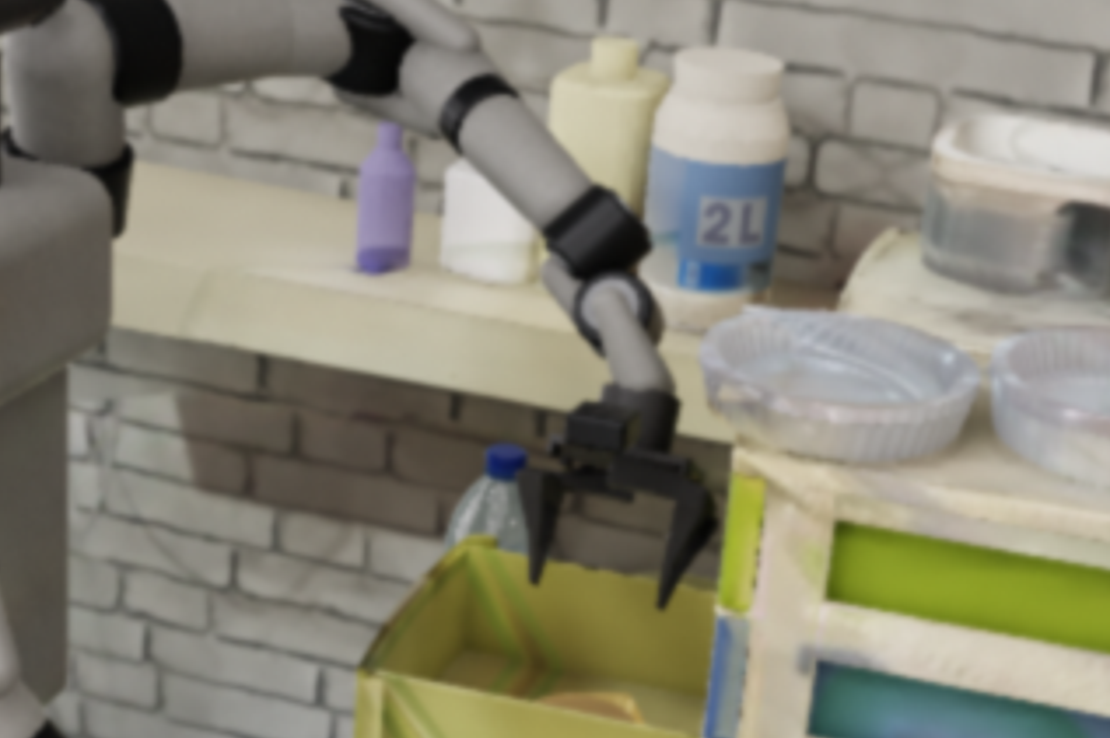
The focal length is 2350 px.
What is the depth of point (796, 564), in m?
1.437
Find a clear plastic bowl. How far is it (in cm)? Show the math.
Position in the image: (877, 375)
Edges: (701, 365), (969, 404)
Size in the image = √((969 − 701)² + (404 − 365)²) = 271 px
True size ≈ 16.5 cm
Depth = focal length × true size ÷ size in the image = 2350 × 16.5 ÷ 271 = 143.1 cm
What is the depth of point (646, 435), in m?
1.619
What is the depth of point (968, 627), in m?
1.431
